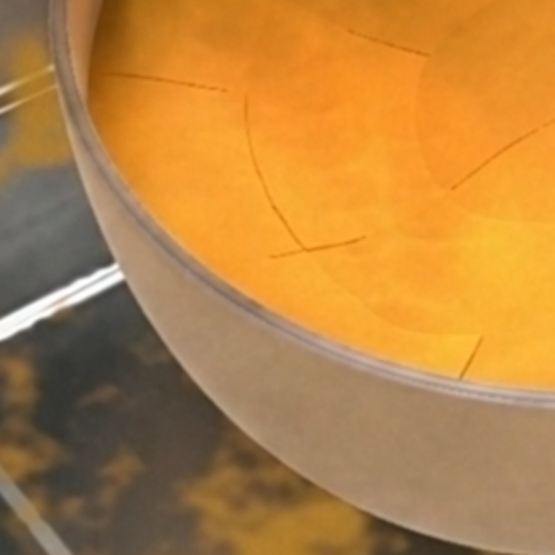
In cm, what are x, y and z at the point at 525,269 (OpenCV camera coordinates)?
(2.7, -0.1, 54.8)

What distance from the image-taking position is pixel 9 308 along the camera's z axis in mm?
598

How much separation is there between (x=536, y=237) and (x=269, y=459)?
0.05 metres

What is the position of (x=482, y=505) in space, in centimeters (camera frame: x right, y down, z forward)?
(2.1, 2.4, 53.4)

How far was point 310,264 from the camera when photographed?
54.9 centimetres

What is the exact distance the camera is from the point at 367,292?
54.9 centimetres

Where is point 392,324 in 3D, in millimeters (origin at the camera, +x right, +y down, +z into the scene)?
(12, 5, 546)

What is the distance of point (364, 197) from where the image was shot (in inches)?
21.99

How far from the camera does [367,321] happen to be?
1.788 feet

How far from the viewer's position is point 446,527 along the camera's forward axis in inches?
21.40

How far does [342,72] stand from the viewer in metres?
0.57

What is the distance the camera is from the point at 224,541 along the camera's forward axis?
1.892 feet

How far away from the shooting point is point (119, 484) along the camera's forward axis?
0.58 m
